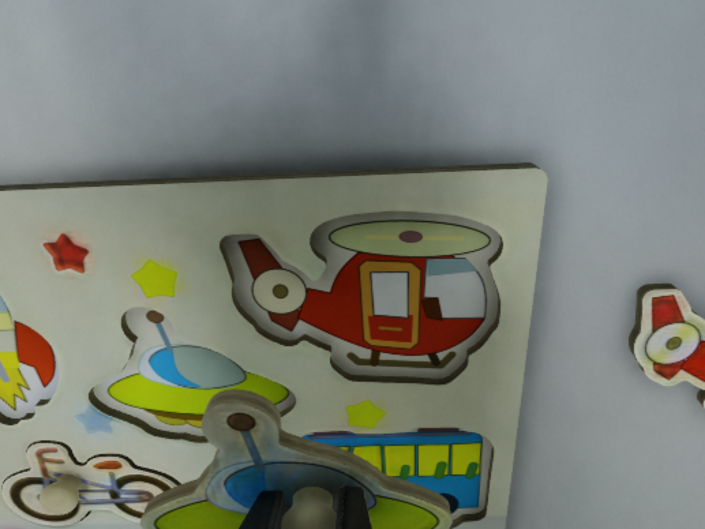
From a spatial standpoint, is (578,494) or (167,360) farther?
(578,494)

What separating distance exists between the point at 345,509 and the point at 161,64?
0.111m

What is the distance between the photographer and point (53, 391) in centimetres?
16.3

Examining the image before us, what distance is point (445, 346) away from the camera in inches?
5.91

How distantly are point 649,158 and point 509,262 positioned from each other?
0.046 meters

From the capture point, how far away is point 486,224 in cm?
12.6

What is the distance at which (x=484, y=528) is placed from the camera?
0.614ft

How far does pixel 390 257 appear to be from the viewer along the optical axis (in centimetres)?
13.5

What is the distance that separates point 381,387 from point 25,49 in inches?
5.45

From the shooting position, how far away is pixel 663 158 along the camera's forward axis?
0.401 ft

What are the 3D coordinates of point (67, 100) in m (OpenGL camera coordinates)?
(-0.075, 0.043, -0.119)

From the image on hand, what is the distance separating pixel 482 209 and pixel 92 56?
0.356ft

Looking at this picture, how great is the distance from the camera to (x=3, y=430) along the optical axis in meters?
0.168

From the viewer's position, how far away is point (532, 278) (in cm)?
13.4

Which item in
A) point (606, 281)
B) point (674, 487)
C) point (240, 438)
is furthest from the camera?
point (674, 487)

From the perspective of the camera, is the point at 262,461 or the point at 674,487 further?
the point at 674,487

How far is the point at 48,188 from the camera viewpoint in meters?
0.125

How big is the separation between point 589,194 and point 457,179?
0.130 ft

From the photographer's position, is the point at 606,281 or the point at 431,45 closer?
the point at 431,45

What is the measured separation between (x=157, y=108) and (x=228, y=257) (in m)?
0.045

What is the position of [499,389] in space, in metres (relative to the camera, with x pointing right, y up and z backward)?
(0.049, -0.041, -0.154)

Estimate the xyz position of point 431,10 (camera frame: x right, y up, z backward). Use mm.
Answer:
(19, 61, -107)

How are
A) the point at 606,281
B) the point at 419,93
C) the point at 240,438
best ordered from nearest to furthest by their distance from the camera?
1. the point at 240,438
2. the point at 419,93
3. the point at 606,281
